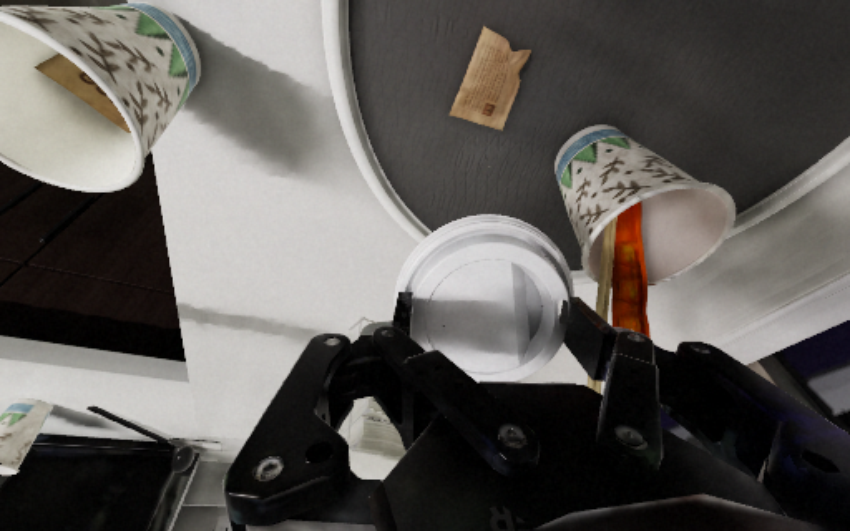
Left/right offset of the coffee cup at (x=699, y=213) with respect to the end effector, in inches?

6.1 inches right, approximately.

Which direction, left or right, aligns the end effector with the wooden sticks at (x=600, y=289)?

Easy: right.

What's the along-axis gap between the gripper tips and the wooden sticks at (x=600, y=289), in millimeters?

57 millimeters forward.

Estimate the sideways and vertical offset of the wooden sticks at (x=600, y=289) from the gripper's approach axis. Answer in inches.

It's 3.6 inches right and 0.6 inches down.

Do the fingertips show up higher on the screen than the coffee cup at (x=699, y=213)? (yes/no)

No.

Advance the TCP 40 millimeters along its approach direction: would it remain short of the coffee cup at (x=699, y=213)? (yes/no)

Yes

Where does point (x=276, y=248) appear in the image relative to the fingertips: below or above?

Point (x=276, y=248) appears above the fingertips in the image.

